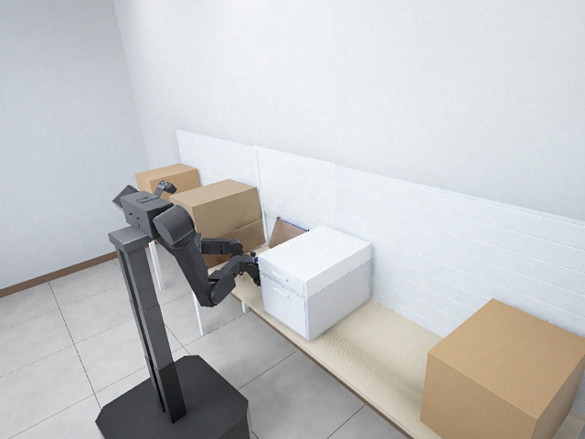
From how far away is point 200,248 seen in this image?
1936mm

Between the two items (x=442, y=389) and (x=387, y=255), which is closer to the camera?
(x=442, y=389)

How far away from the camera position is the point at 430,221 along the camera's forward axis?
1445 mm

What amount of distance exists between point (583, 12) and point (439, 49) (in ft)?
1.277

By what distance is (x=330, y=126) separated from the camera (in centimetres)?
171.0

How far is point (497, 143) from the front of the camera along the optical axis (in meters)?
1.169

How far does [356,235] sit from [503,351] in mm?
834

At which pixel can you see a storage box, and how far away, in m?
[305, 272], 1.519 m

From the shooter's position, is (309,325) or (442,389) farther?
(309,325)

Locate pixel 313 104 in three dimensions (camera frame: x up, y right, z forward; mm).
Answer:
(549, 98, 1755)

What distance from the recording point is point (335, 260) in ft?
5.231

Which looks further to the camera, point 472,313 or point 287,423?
point 287,423

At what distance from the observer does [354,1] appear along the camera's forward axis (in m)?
1.415

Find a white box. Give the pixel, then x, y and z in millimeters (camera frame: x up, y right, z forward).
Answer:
(340, 304), at (-386, 219, 1673)

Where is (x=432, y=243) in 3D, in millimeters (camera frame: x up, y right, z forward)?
(-97, 561, 1466)

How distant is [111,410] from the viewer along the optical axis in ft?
6.256

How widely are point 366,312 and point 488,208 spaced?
762 millimetres

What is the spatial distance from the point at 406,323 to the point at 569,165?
925 millimetres

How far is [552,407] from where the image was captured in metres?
0.966
